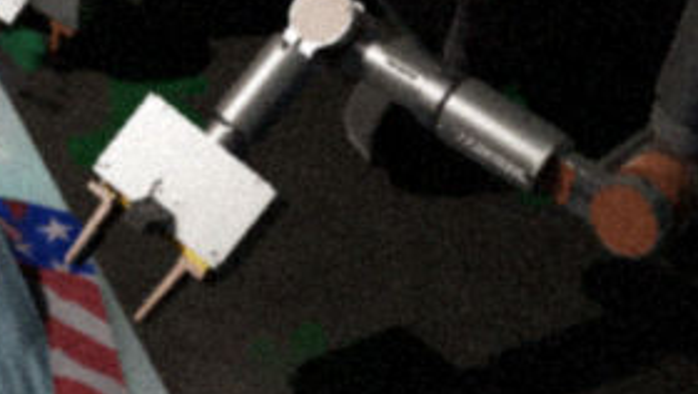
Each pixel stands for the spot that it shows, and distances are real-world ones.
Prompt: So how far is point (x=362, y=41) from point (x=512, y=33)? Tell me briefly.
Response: Point (x=362, y=41) and point (x=512, y=33) are 0.7 feet apart.

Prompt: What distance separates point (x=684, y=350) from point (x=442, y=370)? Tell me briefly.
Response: distance from point (x=684, y=350) to point (x=442, y=370) is roughly 0.9 feet

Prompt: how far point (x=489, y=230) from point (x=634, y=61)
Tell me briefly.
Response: Between point (x=489, y=230) and point (x=634, y=61), the distance is 1.0 feet.

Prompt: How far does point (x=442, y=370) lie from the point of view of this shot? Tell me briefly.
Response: Point (x=442, y=370) appears at a camera distance of 6.2 feet.

